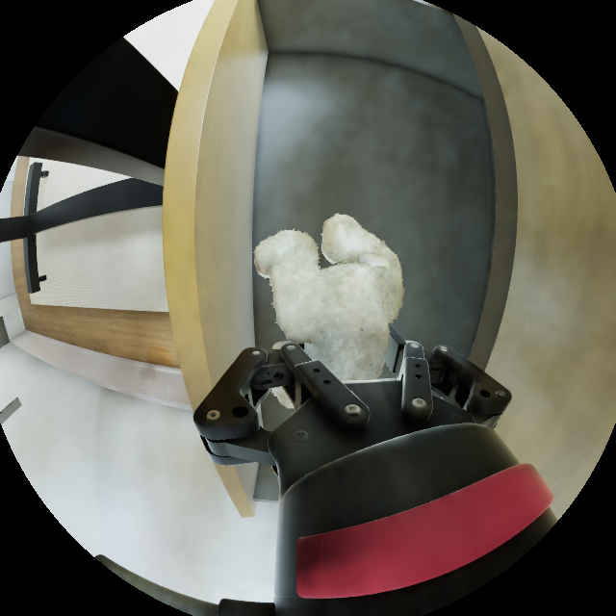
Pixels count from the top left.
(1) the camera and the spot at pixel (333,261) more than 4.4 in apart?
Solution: Yes.
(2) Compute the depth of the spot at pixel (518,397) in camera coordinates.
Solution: It's about 3.6 in away.
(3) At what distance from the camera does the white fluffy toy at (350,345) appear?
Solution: It's about 4.3 in away.
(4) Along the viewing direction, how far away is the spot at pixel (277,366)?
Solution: Around 4.5 in.
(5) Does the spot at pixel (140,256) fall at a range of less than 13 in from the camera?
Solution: No.
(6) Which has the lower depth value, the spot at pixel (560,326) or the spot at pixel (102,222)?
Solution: Pretty sure it's the spot at pixel (560,326).
